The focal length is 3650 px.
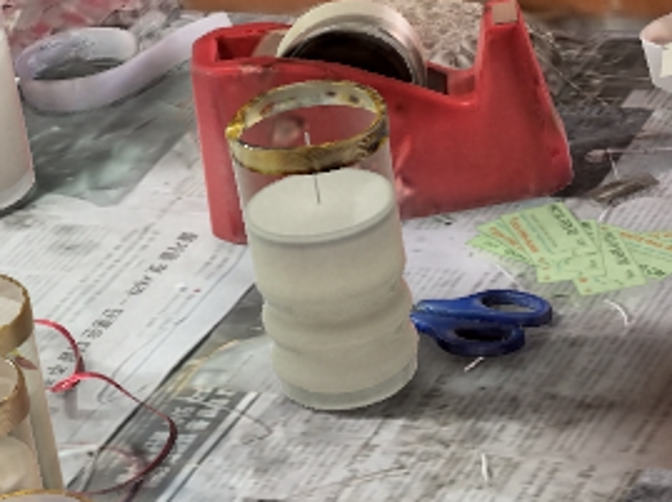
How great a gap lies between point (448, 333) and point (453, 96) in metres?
0.185

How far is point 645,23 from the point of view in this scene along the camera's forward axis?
222.1 centimetres

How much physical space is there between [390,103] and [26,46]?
1.194 feet

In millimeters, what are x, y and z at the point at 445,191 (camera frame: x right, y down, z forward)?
(61, -33, 2041)

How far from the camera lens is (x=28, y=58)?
2300 millimetres

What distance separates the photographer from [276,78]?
201.1 cm

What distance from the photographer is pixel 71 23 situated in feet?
7.593

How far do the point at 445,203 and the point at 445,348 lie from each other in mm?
162

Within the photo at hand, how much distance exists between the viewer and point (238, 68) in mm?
2012

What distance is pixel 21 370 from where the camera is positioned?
162.8 cm

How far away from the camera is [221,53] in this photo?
2.057m

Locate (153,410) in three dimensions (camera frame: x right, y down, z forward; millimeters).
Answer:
(-94, 83, 1888)

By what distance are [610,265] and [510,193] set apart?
0.111 metres

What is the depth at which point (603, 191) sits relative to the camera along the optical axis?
2.039 meters

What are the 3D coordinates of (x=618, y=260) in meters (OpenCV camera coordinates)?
(0.151, 0.005, 1.957)

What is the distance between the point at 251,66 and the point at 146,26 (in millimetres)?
338

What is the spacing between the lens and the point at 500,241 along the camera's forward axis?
1994 mm
